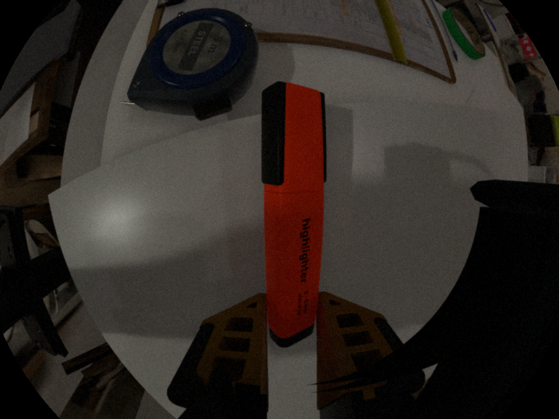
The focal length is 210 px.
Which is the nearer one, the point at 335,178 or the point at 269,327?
the point at 269,327

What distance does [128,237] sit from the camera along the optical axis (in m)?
0.112

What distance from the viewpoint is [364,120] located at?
125 millimetres

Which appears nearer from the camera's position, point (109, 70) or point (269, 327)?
point (269, 327)

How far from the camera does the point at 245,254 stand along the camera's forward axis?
125mm

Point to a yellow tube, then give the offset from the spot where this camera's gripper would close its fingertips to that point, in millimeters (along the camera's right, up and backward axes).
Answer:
[384, 7], offset (100, 251, -19)

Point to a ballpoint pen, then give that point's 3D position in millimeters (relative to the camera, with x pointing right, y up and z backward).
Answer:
(452, 50), at (220, 202, -142)

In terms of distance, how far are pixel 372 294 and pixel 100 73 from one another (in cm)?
36.6

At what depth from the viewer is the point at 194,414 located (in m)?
0.032

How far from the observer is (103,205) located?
0.107 m

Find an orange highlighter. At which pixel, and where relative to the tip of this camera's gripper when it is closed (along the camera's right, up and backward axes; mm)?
(292, 180), offset (-2, 56, 27)

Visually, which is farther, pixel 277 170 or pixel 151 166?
pixel 151 166

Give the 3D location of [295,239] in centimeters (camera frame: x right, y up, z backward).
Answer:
(0.6, -1.2, -8.1)

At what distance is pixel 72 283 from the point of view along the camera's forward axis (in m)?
0.524

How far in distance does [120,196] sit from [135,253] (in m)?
0.039

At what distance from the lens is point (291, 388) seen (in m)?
0.150

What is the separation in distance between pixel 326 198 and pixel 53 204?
0.702 ft

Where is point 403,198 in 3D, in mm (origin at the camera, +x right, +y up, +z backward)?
(92, 8, -137)

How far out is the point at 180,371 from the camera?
46 mm

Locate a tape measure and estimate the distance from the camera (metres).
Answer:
(216, 71), 0.087 metres

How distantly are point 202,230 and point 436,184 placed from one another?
0.602 feet
